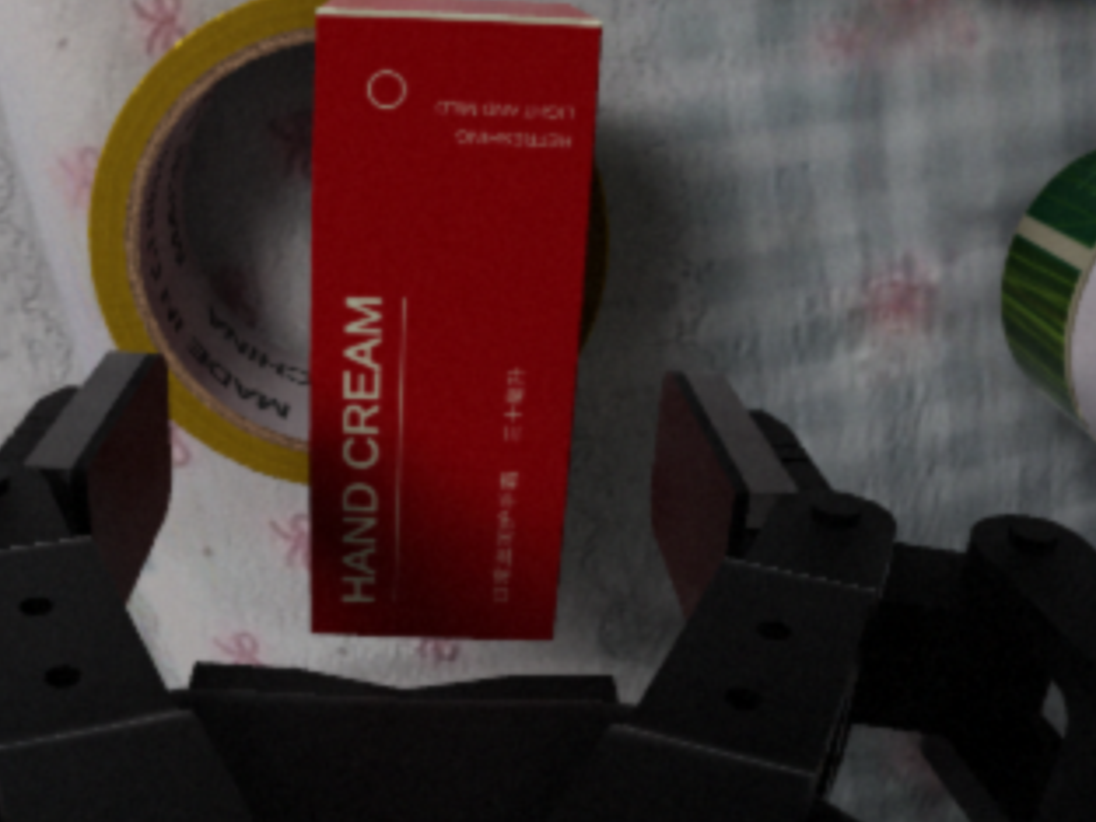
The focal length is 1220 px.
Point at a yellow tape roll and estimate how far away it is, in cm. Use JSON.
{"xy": [264, 379], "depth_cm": 24.0}
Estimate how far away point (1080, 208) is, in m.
0.24
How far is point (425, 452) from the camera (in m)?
0.18
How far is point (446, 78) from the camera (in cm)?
16.7
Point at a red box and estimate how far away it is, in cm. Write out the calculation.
Pixel: (393, 369)
Edges: (312, 314), (581, 322)
Apparent size = sqrt((581 - 312)^2 + (322 - 314)^2) = 269 px
True size ≈ 3.9 cm
Depth = focal length * true size / apparent size = 1220 * 3.9 / 269 = 17.7 cm
